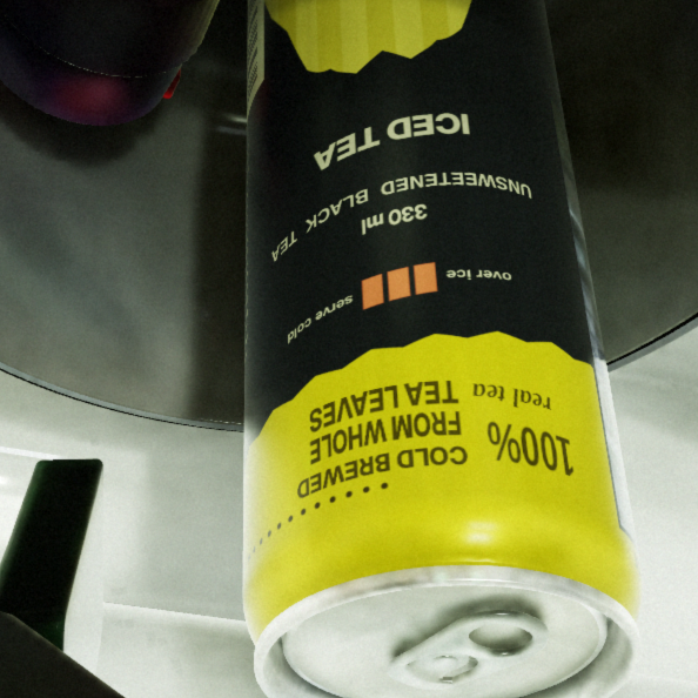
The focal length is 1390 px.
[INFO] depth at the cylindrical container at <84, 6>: 233 millimetres
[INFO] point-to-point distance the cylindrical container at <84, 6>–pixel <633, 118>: 107 millimetres
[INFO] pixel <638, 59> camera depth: 277 millimetres
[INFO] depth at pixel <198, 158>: 296 millimetres
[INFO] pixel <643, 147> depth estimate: 267 millimetres
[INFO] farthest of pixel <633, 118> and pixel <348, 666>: pixel <633, 118>
